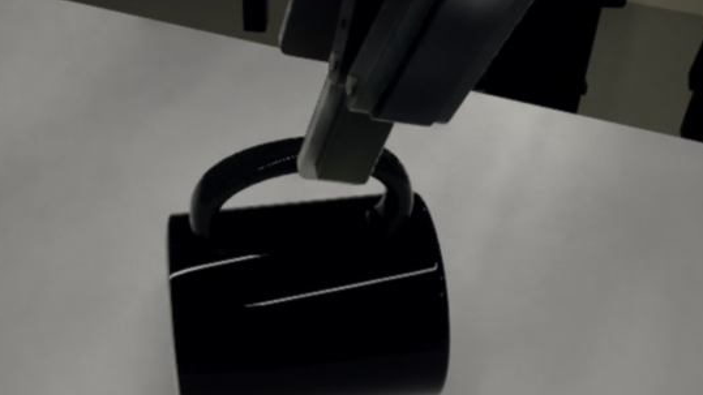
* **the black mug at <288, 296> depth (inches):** 12
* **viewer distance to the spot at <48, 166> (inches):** 19
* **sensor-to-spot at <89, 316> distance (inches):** 15
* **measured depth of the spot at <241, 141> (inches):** 20
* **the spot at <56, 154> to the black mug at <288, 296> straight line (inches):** 9
